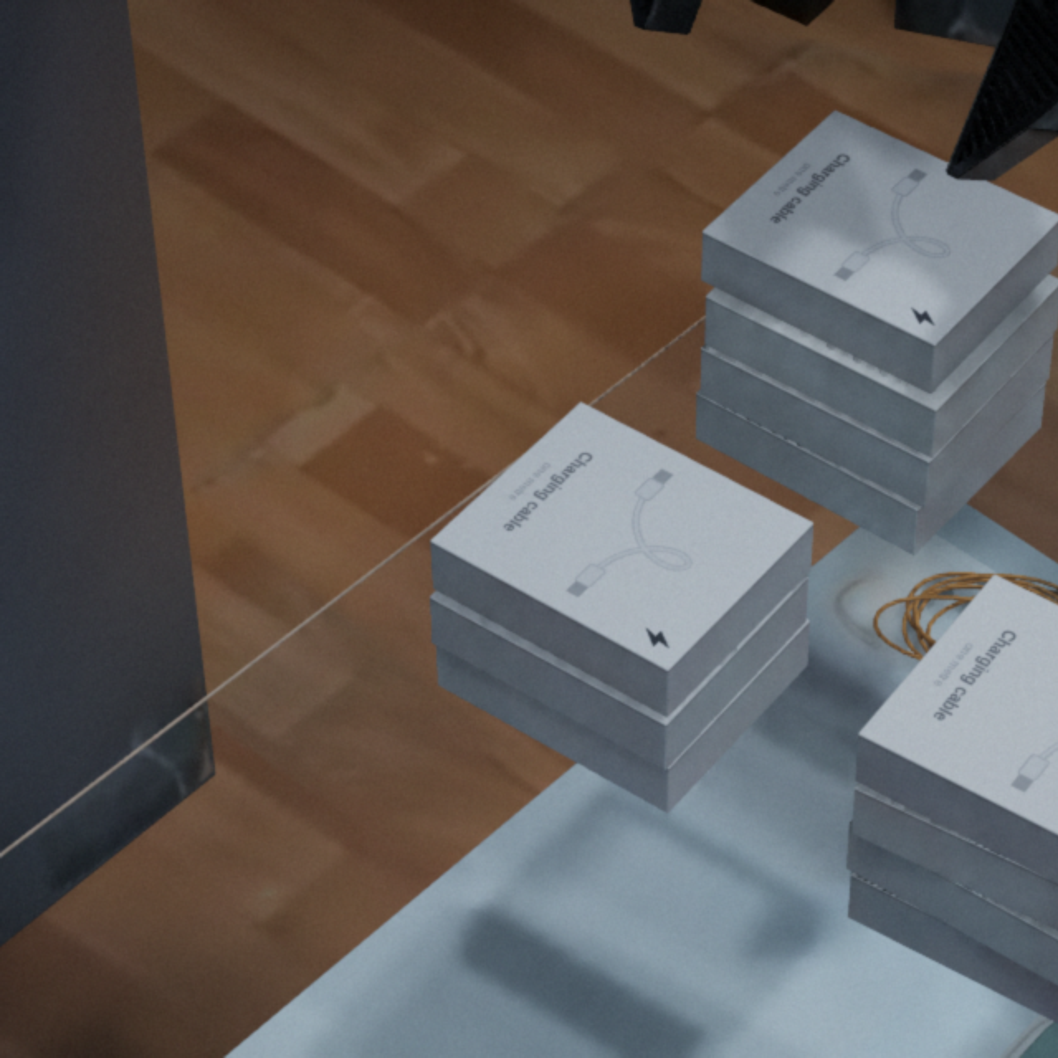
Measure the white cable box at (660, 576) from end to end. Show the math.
Real size ≈ 8.3 cm
Opposite edges: (492, 483), (754, 628)
Size in the image = √((754 - 492)² + (628 - 483)²) = 299 px
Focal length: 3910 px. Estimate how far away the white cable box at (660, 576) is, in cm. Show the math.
Distance from the camera = focal length × real size / size in the image = 3910 × 8.3 / 299 = 108.5 cm
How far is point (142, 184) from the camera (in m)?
1.994
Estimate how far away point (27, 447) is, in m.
2.024
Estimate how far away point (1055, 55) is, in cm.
100.8
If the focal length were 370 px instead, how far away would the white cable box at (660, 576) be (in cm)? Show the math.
Distance from the camera = focal length × real size / size in the image = 370 × 8.3 / 299 = 10.3 cm
